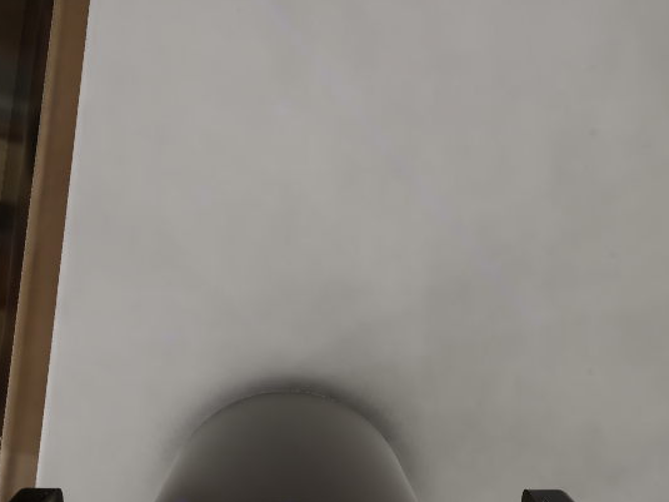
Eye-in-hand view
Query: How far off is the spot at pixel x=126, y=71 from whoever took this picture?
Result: Approx. 244 millimeters.
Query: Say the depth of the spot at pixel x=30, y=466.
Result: Approx. 287 millimeters.
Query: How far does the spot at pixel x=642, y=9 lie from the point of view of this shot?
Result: Approx. 254 millimeters.
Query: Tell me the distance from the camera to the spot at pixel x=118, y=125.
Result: Approx. 245 millimeters.
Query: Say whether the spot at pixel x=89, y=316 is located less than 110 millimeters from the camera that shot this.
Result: Nope.
